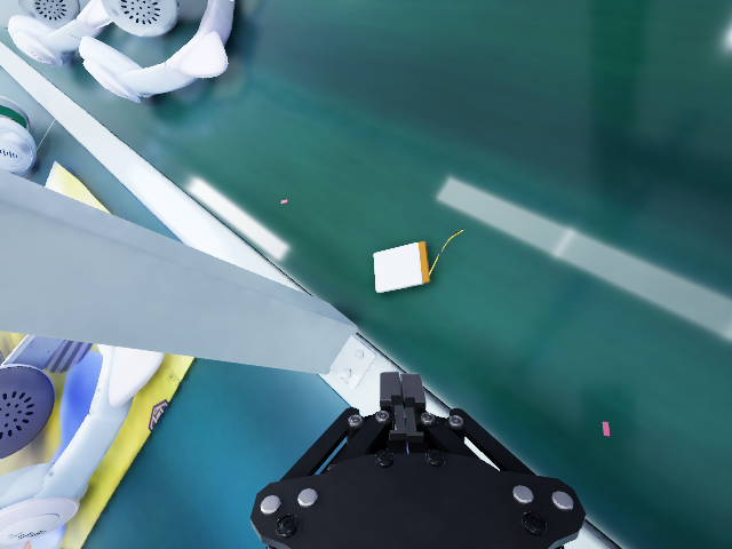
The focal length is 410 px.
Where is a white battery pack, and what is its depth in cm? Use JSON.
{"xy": [387, 263], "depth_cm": 30.1}
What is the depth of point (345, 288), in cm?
31.9
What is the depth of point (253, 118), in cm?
43.4
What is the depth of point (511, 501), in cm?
11.2
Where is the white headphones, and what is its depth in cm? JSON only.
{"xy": [40, 488], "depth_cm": 33.4}
